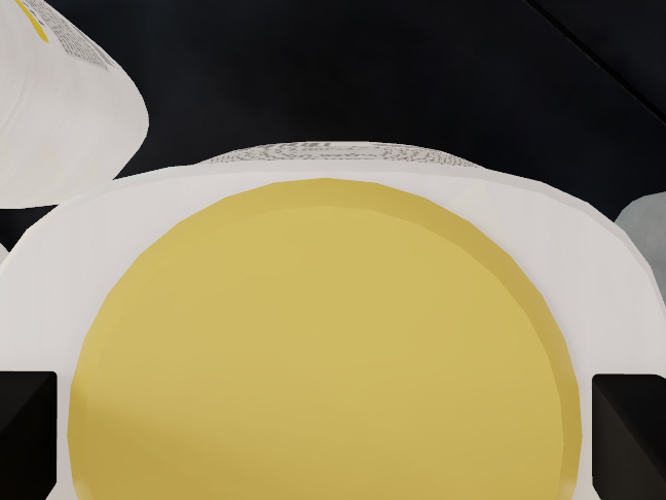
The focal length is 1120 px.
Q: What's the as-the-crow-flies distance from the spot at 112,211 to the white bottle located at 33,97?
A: 4 in
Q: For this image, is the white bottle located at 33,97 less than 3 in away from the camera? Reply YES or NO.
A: NO
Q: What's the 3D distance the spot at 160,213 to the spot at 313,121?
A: 11 in
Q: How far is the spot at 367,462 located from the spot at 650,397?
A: 1 in
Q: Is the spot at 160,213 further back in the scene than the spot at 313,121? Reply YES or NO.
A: NO
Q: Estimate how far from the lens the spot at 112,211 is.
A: 4 in
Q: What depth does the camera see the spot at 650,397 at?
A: 3 in
